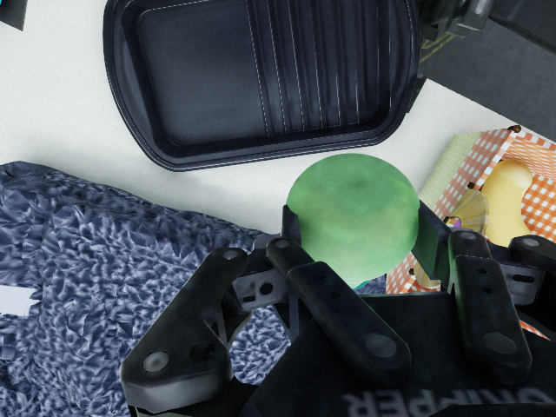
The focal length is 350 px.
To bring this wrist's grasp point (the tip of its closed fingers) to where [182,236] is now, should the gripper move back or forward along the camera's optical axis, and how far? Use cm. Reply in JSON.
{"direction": "forward", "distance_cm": 14.1}

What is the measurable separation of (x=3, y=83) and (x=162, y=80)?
0.484 feet

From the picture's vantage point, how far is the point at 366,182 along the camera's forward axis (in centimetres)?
15.1

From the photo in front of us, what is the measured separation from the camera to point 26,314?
328 millimetres

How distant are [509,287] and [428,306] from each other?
0.045m

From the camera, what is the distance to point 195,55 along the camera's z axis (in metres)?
0.308

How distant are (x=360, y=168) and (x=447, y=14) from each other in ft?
0.681

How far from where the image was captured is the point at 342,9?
0.293m

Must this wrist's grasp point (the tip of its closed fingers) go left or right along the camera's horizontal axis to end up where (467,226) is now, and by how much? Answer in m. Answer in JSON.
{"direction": "right", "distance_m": 0.096}

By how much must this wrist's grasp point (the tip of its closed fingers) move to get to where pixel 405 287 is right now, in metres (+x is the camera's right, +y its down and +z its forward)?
(0.070, 0.061, 0.115)

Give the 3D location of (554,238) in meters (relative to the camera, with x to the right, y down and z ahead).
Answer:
(0.300, 0.032, 0.378)

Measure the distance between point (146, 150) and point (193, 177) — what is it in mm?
56

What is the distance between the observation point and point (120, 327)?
1.109 feet

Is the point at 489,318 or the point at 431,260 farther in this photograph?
the point at 431,260

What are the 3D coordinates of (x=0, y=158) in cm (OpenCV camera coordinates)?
(-27.7, -5.0, 34.9)

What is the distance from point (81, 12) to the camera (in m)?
0.298

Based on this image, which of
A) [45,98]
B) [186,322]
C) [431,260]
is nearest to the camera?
[186,322]

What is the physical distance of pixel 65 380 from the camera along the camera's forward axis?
1.137 ft

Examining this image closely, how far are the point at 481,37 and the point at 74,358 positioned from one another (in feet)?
3.965

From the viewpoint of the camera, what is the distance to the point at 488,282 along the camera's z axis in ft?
0.300

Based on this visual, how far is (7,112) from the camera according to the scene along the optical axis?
0.331m

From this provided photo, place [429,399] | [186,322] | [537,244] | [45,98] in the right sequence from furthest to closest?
[45,98]
[537,244]
[186,322]
[429,399]

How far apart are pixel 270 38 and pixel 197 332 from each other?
11.04 inches

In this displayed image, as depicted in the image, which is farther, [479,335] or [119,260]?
[119,260]

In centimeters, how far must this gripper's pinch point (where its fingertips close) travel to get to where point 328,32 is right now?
20.1

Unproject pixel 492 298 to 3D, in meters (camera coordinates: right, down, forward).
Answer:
(0.053, 0.022, 0.086)

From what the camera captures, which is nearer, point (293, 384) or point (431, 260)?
point (293, 384)
